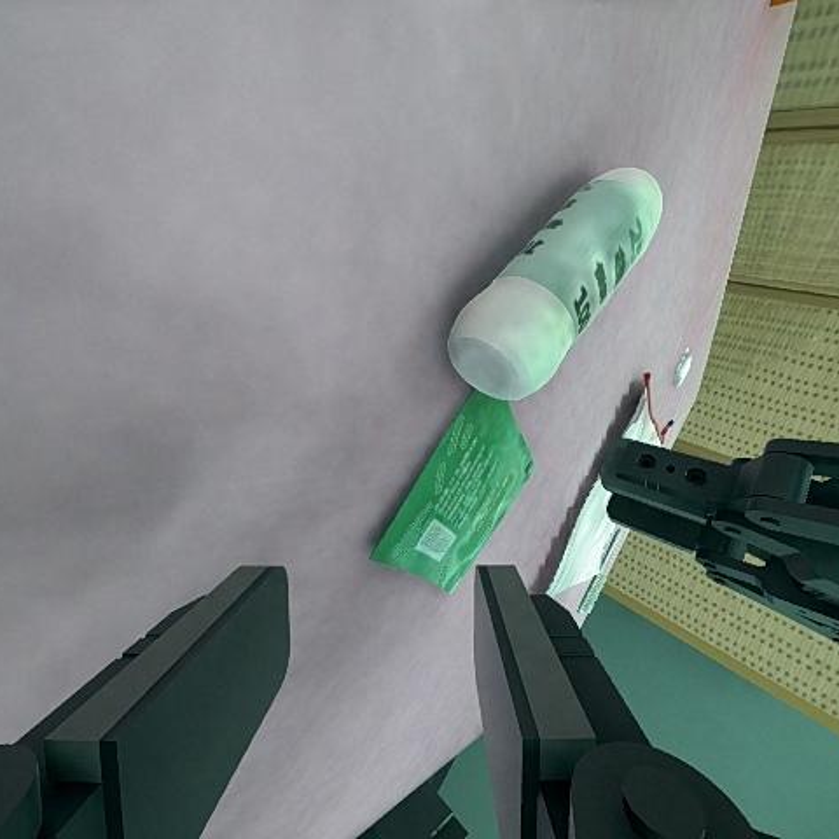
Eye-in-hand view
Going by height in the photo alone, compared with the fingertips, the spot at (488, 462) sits higher.
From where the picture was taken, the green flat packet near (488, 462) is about 18.5 centimetres away.
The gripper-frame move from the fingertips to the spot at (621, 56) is 8.2 centimetres to the right, 16.9 centimetres up and 10.1 centimetres forward.
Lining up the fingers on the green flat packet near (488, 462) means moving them 3.5 centimetres to the right and 0.6 centimetres up.
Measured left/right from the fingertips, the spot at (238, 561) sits 4.2 centimetres to the left.
